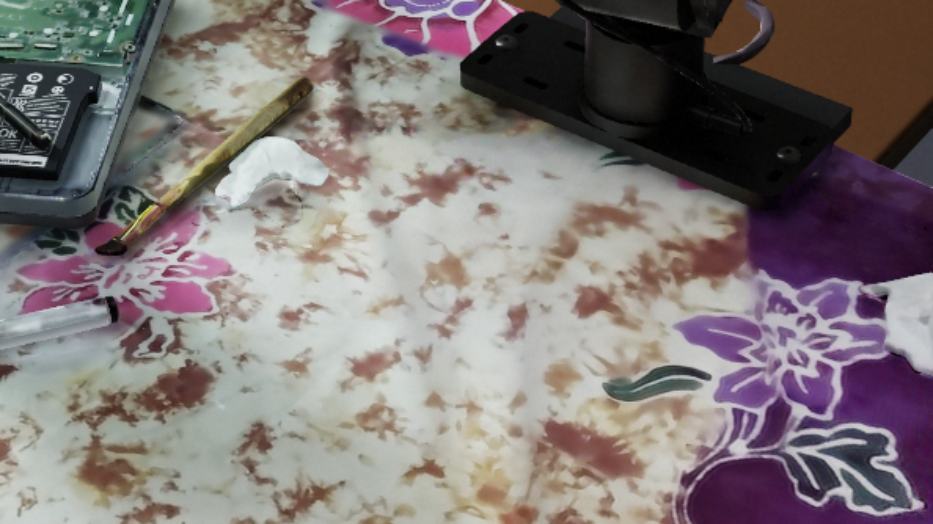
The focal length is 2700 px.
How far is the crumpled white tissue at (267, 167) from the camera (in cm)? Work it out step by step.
Real size ≈ 5.0 cm
Endpoints: (221, 179), (312, 156)
Size in pixels = √((312 - 221)² + (179 - 156)²) = 94 px
Depth = focal length × real size / size in pixels = 2700 × 5.0 / 94 = 143.6 cm
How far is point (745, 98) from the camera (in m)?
1.434
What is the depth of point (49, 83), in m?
1.443
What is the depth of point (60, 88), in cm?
143.9
